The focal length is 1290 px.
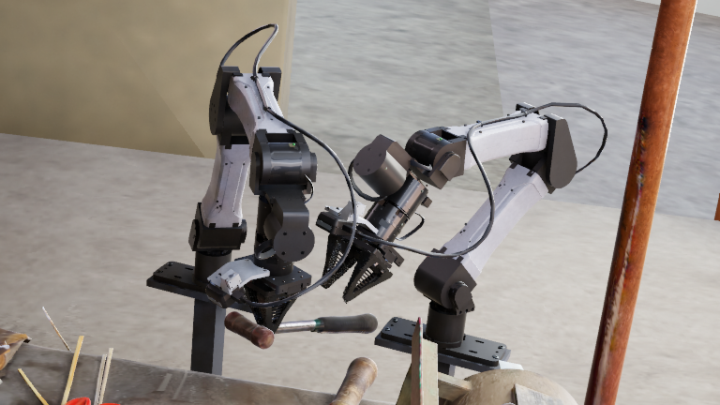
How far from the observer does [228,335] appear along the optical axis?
265.4 centimetres

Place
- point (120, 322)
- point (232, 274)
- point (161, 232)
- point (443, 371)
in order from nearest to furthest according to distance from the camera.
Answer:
point (232, 274) < point (443, 371) < point (120, 322) < point (161, 232)

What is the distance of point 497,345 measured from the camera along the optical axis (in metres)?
2.104

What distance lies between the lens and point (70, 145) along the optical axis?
366.3 centimetres

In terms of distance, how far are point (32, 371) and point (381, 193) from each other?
1.894 feet

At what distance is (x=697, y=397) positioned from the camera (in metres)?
2.556

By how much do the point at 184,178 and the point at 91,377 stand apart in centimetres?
162.3

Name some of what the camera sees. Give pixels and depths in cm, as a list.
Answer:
- wooden club (366,372): 193.9 cm
- small hammer (335,324): 193.8 cm

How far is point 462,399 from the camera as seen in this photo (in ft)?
5.192

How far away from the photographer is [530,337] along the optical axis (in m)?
2.753

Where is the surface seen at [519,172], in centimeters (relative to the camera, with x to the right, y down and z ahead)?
(25.8, -4.9, 208.3)

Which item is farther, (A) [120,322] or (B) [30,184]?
(B) [30,184]

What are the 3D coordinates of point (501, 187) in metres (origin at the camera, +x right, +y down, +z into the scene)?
(0.228, -0.025, 2.086)

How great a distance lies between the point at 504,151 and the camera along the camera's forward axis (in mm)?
2010

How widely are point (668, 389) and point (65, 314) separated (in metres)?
1.242

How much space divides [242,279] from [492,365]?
1.620 feet

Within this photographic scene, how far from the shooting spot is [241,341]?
8.631 ft

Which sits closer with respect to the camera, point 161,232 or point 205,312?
point 205,312
